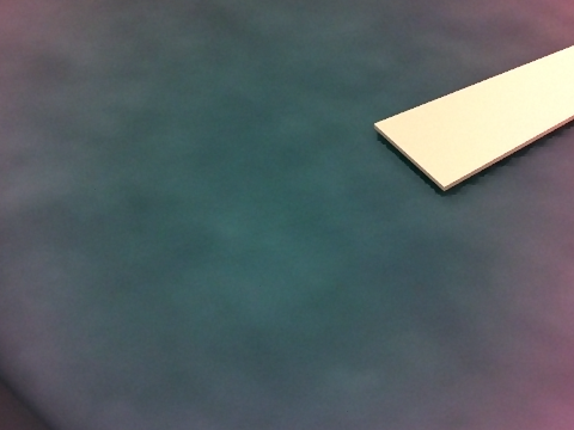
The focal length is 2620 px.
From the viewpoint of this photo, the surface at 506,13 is 20.9 in away.
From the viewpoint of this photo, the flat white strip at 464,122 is 19.7 in away.
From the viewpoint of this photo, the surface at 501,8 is 21.0 in away.
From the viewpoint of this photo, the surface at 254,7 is 21.1 in away.
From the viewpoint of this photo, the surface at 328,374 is 17.9 in away.
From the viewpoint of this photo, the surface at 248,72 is 20.5 in away.
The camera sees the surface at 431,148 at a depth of 19.5 in.
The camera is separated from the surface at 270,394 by 17.7 in.
